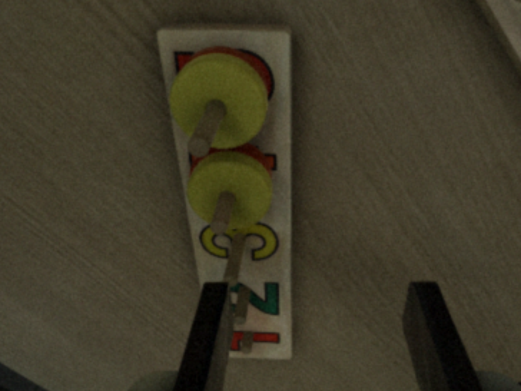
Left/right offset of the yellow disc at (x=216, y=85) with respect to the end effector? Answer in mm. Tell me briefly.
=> Something like 36 mm to the left.
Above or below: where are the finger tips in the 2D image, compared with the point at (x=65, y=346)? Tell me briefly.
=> The finger tips appear above the point at (x=65, y=346) in the 2D image.
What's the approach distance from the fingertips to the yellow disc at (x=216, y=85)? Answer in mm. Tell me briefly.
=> The yellow disc at (x=216, y=85) is 53 mm ahead.
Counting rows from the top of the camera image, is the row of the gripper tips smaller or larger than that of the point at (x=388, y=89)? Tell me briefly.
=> The row number is larger for the gripper tips.
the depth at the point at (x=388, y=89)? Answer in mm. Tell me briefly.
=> 181 mm from the camera.
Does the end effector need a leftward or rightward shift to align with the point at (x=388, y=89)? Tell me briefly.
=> Right, as far as I can tell.
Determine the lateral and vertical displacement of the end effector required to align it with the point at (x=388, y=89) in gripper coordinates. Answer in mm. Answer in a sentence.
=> It's 35 mm to the right and 34 mm up in the gripper's frame.
